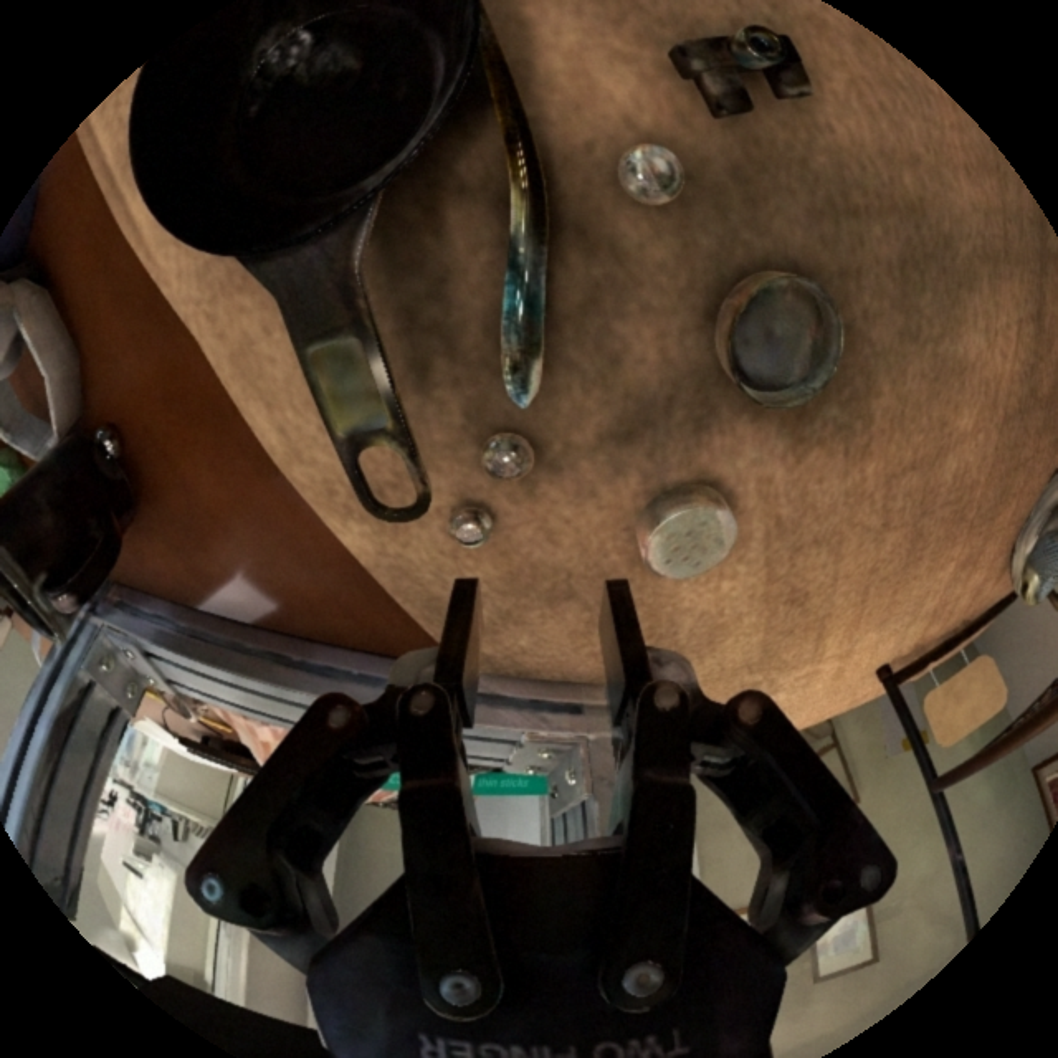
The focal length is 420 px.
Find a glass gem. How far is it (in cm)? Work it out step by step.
Pixel: (473, 523)
Edges: (446, 527), (492, 527)
Apparent span = 492 - 446 = 46 px
Real span ≈ 1.8 cm
Distance from the camera = focal length * real span / apparent span = 420 * 1.8 / 46 = 16.4 cm
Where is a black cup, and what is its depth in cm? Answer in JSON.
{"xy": [75, 511], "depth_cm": 10.8}
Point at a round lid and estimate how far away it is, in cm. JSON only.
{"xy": [786, 371], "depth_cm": 11.6}
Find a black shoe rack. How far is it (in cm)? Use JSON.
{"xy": [886, 675], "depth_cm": 28.4}
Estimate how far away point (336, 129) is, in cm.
6.6
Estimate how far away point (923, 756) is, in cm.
21.4
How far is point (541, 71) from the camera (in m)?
0.061
